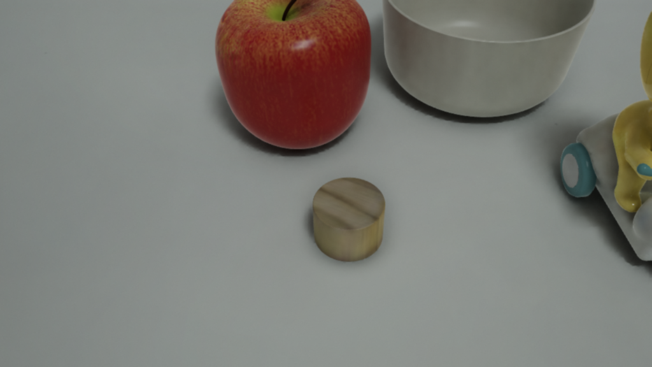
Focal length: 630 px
What's the range from the camera to the small wooden disc at (361, 204)?
A) 123.1 cm B) 45.0 cm C) 27.2 cm D) 74.5 cm
C
What's the distance from my viewpoint to the red apple at (286, 98)?
A) 28.8 cm B) 62.4 cm C) 134.8 cm
A
Guess how far the spot at pixel (23, 23) is from the lens.
A) 20.1 cm B) 29.1 cm C) 13.8 cm D) 42.1 cm
D
What is the distance between the camera and the spot at pixel (591, 55)?
A) 68.6 cm B) 21.8 cm C) 38.6 cm D) 121.7 cm
C
